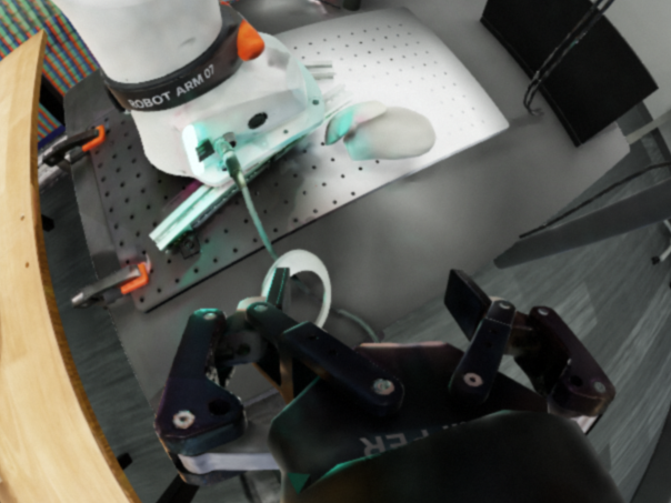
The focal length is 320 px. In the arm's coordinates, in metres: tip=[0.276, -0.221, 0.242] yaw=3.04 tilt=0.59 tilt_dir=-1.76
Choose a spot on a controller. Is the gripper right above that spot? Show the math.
Controller: at (290, 260)
Where the gripper would land: (329, 298)
Gap right in the picture ≈ -0.044 m
Gap up in the picture ≈ 0.027 m
Picture right, in the arm's axes = (cos(yaw), sin(yaw)) = (cos(3.04), sin(3.04)) = (-0.995, 0.101)
Picture up, in the arm's axes = (-sin(yaw), cos(yaw)) = (-0.101, -0.995)
Move = gap right · picture right + gap up · picture up = -0.044 · (-0.995, 0.101) + 0.027 · (-0.101, -0.995) = (0.041, -0.031) m
New position = tip + move = (0.276, -0.221) + (0.041, -0.031) = (0.317, -0.252) m
Distance to move = √(0.041² + (-0.031)²) = 0.051 m
Lined up (within 0.02 m)? 0.051 ≥ 0.02, so no
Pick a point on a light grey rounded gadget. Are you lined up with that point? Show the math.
Light grey rounded gadget: at (399, 130)
Where the gripper would land: (329, 298)
Gap right in the picture ≈ 0.064 m
Gap up in the picture ≈ 0.165 m
Picture right, in the arm's axes = (cos(yaw), sin(yaw)) = (cos(3.04), sin(3.04)) = (-0.995, 0.101)
Picture up, in the arm's axes = (-sin(yaw), cos(yaw)) = (-0.101, -0.995)
Move = gap right · picture right + gap up · picture up = 0.064 · (-0.995, 0.101) + 0.165 · (-0.101, -0.995) = (-0.080, -0.158) m
New position = tip + move = (0.276, -0.221) + (-0.080, -0.158) = (0.196, -0.379) m
Distance to move = √((-0.080)² + (-0.158)²) = 0.177 m
Lined up (within 0.02 m)? 0.177 ≥ 0.02, so no
